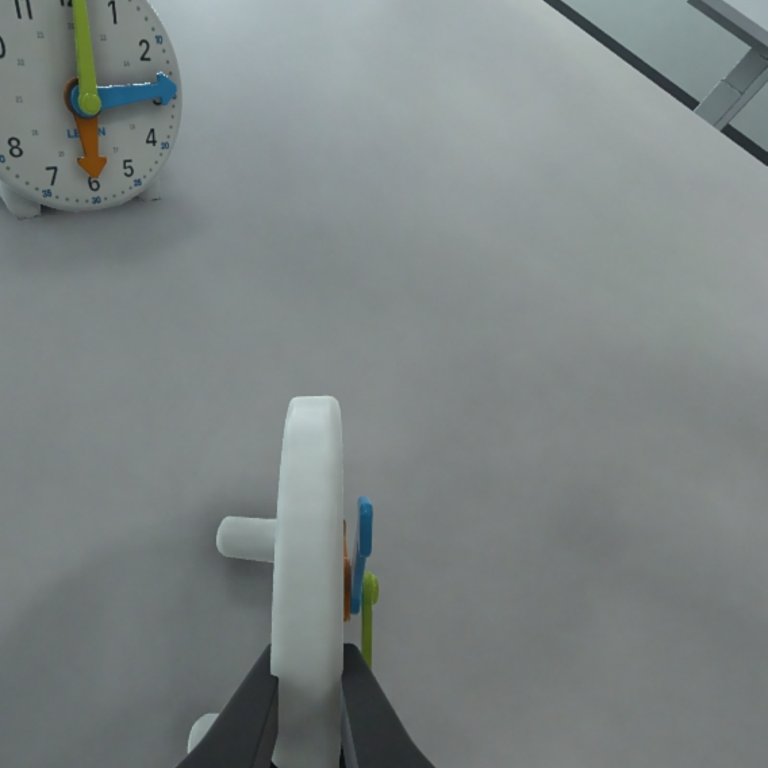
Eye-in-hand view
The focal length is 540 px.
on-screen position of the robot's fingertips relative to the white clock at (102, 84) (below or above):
below
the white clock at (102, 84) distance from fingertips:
23.8 centimeters
